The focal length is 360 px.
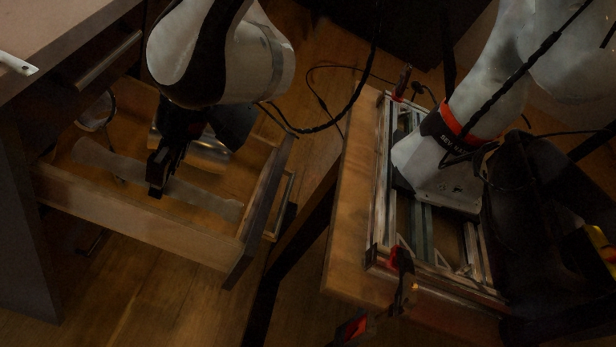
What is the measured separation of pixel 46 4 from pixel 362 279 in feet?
1.916

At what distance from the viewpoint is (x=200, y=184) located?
0.749m

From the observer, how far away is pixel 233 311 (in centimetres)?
122.3

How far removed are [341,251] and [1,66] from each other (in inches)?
20.00

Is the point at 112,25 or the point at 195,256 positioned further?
the point at 195,256

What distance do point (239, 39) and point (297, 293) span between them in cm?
114.5

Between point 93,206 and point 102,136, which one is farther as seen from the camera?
point 102,136

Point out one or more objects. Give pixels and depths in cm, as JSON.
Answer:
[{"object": "lowest drawer", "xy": [86, 244], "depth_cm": 91.5}]

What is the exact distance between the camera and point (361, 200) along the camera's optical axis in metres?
0.710

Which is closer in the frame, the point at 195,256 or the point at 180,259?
the point at 195,256

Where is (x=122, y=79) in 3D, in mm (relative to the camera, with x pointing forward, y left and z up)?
(723, 371, 187)

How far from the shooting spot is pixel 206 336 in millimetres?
1144

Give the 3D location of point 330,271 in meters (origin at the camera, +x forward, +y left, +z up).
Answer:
(0.586, -0.037, -0.159)

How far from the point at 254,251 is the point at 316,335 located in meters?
0.849

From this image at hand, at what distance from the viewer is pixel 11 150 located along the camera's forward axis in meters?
0.459

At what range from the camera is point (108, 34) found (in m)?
0.568

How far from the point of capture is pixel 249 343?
1.022 metres

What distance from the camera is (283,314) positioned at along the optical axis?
1288 millimetres
